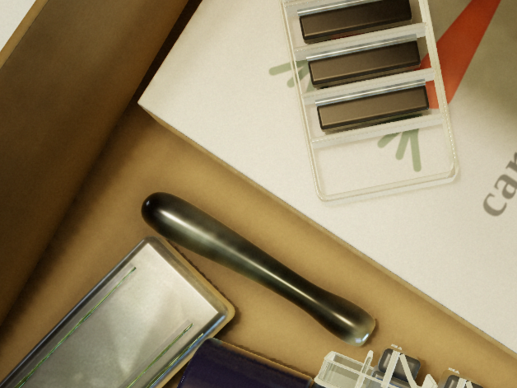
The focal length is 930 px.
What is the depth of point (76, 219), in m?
0.29
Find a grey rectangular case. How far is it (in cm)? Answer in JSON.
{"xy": [157, 331], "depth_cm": 27.2}
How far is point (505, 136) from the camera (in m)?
0.26
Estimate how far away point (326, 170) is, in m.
0.26
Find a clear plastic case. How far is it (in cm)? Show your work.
Pixel: (320, 21)
Edge pixels: (296, 96), (440, 67)
Apparent size = √((440 - 296)² + (96 - 67)²) = 147 px
Real size ≈ 3.9 cm
Distance from the camera = focal length × real size / apparent size = 930 × 3.9 / 147 = 24.7 cm
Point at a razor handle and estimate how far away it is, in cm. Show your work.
Pixel: (156, 208)
Edge pixels: (144, 200), (371, 332)
Apparent size = √((371 - 144)² + (332 - 200)²) = 263 px
Real size ≈ 7.8 cm
Distance from the camera = focal length × real size / apparent size = 930 × 7.8 / 263 = 27.6 cm
